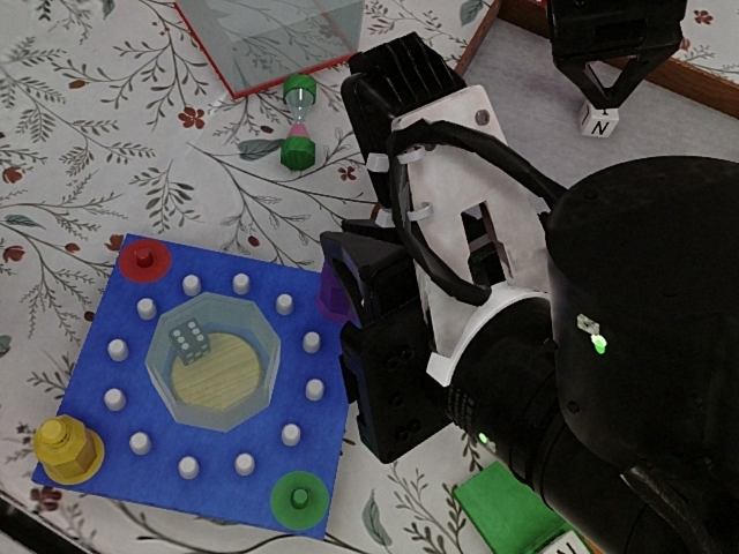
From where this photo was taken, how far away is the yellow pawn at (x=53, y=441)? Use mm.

326 millimetres

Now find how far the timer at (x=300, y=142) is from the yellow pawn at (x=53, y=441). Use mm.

235 millimetres

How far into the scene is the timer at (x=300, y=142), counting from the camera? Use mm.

476 millimetres

